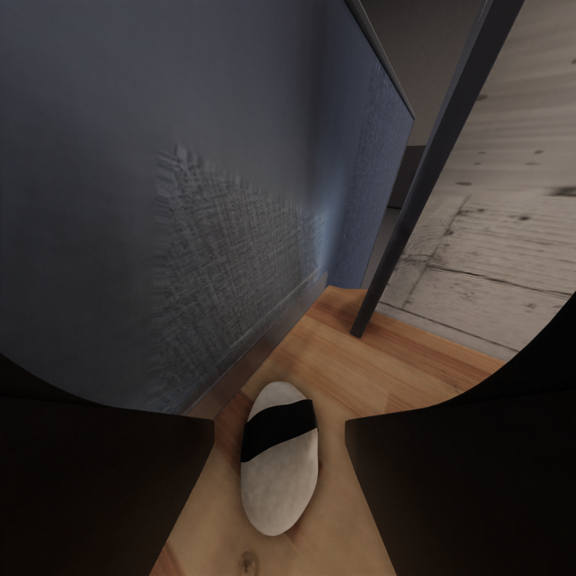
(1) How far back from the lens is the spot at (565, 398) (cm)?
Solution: I'd say 1.9 cm.
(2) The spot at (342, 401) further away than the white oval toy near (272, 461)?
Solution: Yep
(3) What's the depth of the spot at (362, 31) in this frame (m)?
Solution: 0.154 m, roughly.
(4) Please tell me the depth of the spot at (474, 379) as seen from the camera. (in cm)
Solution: I'd estimate 12.9 cm.
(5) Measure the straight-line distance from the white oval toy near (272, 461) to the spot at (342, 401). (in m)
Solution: Looks like 0.063 m.
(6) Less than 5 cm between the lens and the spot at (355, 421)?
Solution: Nope
